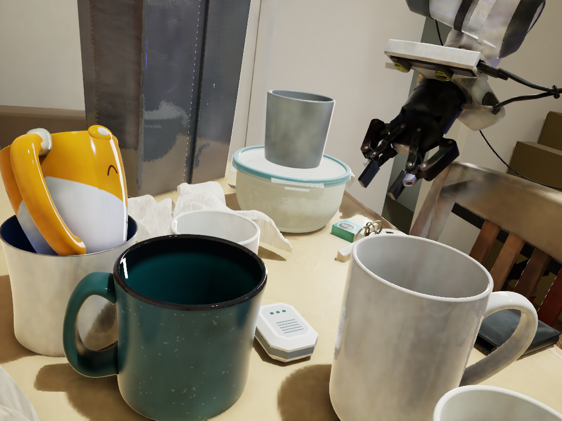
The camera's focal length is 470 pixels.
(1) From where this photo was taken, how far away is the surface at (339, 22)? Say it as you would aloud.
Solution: two hundred seven centimetres
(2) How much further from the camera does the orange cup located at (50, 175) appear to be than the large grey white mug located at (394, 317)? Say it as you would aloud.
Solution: five centimetres
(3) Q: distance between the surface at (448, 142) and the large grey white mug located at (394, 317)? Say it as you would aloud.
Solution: forty-two centimetres
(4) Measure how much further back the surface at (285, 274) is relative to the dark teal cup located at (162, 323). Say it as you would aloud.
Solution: twenty-four centimetres
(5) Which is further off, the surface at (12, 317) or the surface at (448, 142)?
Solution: the surface at (448, 142)
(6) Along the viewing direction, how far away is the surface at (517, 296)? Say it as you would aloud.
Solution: thirty-one centimetres
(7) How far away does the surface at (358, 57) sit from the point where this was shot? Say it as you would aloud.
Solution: two hundred sixteen centimetres
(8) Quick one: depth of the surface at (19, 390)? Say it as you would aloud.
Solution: twenty-six centimetres
